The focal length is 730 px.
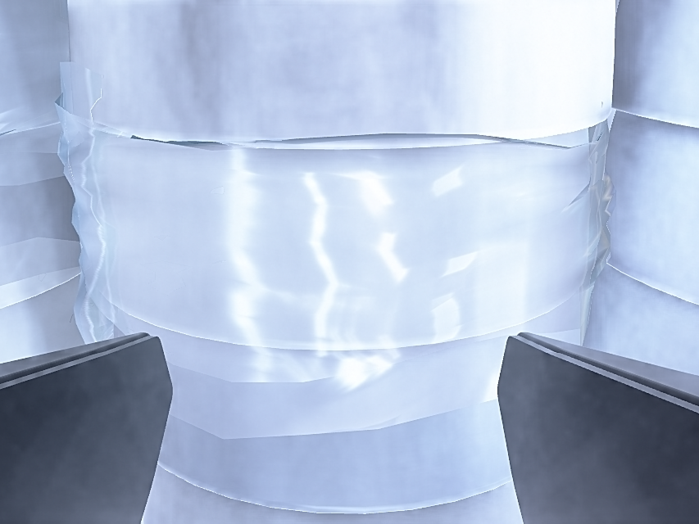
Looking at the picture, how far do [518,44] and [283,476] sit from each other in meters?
0.088

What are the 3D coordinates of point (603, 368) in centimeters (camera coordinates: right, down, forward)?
(2.2, 0.9, 6.2)

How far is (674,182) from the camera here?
0.496 ft

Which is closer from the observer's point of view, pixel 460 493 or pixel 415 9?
pixel 415 9

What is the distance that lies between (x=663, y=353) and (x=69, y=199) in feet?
0.453

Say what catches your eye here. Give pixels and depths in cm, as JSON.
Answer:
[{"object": "plastic-wrapped cylinder", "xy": [478, 235], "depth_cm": 11.5}]

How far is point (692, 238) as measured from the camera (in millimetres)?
149

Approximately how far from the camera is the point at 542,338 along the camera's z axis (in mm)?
83

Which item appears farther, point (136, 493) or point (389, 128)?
point (389, 128)

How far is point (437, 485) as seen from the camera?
14.1 centimetres

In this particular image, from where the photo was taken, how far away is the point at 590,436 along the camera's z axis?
0.206 ft

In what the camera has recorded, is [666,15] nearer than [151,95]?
No

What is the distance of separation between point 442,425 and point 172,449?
2.19 inches

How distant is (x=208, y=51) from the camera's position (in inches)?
4.47

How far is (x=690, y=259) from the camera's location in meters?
0.149

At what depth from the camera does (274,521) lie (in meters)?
0.149

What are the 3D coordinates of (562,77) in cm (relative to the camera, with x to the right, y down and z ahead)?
(3.6, -3.1, 12.4)
